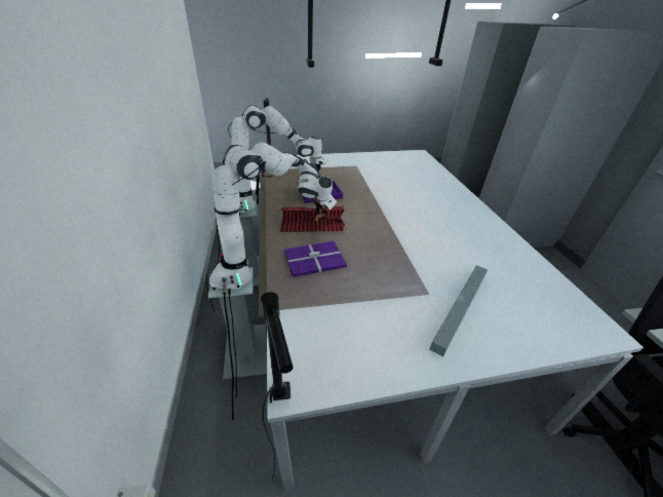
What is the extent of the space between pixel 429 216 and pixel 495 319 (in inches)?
35.49

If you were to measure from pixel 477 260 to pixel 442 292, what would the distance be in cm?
36.9

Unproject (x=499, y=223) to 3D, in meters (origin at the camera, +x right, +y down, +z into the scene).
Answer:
(1.093, -0.163, 2.134)

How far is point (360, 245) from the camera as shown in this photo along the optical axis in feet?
6.228

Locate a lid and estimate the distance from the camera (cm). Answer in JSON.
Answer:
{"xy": [324, 255], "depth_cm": 178.7}

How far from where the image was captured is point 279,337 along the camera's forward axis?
0.786 m

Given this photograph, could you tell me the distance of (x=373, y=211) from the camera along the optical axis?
2.225m

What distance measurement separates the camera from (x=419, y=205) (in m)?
2.299

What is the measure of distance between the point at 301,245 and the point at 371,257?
16.16 inches

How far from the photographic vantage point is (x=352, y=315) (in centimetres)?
147.1

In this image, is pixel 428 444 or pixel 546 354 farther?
pixel 428 444

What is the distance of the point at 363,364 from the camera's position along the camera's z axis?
1273mm

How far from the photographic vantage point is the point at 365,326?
142.5 cm

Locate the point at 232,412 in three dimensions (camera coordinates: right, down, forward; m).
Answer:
(-0.562, 0.924, 1.800)

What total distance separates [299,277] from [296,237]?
362mm

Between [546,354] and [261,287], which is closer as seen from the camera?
[546,354]

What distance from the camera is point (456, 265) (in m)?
1.777

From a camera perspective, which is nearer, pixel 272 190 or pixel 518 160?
pixel 272 190
